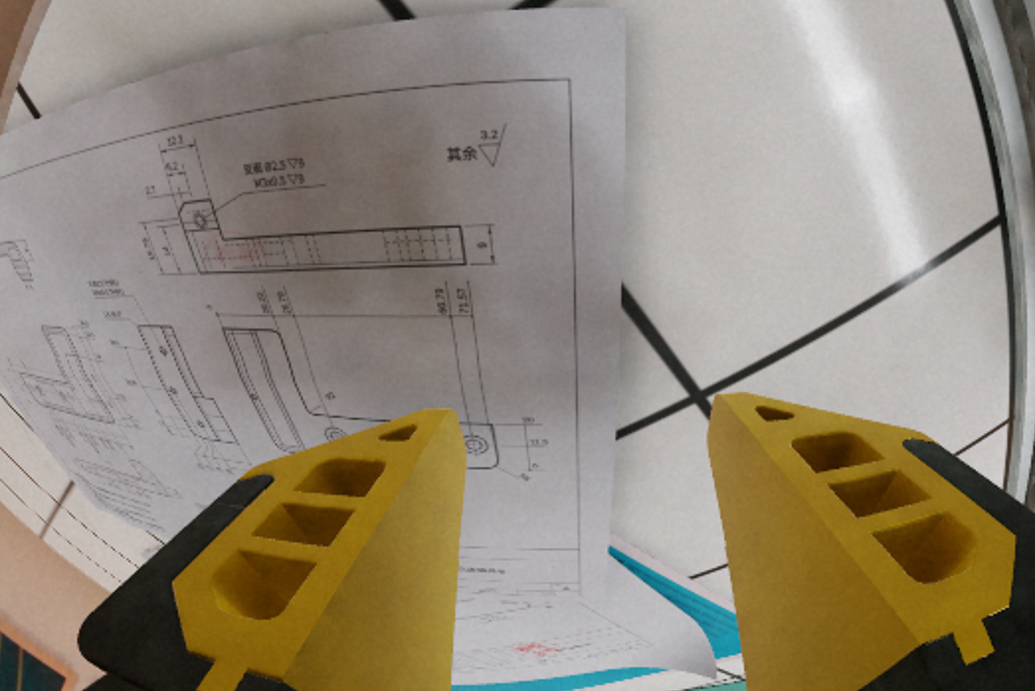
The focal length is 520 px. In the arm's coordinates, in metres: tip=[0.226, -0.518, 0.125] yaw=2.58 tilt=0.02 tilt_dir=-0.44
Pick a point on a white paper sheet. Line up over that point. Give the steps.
White paper sheet: at (648, 622)
Spot straight below the gripper: (583, 331)
Error right in the picture ≈ 0.025 m
Error up in the picture ≈ -0.175 m
Picture right, in the arm's axes = (cos(yaw), sin(yaw)) = (cos(2.58), sin(2.58)) = (-0.846, 0.533)
Picture up, in the arm's axes = (-sin(yaw), cos(yaw)) = (-0.533, -0.846)
Move = error right · picture right + error up · picture up = 0.025 · (-0.846, 0.533) + (-0.175) · (-0.533, -0.846) = (0.072, 0.161) m
New position = tip + move = (0.226, -0.518) + (0.072, 0.161) = (0.298, -0.357) m
Distance to move = √(0.072² + 0.161²) = 0.176 m
Already lined up (within 0.02 m)? 0.176 ≥ 0.02, so no
